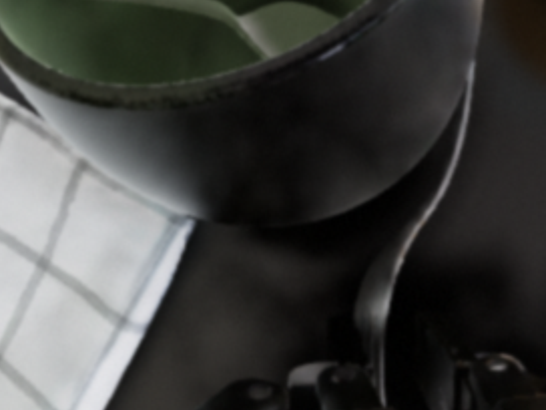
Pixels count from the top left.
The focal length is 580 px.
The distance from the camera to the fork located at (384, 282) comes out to 0.155 metres.
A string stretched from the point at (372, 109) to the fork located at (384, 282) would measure 0.076 metres.
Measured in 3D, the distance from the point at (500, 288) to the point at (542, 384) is 0.053 metres.
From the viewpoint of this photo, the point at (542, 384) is 0.118 metres away.
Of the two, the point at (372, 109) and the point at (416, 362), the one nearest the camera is the point at (372, 109).
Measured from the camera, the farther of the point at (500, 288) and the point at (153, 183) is the point at (500, 288).
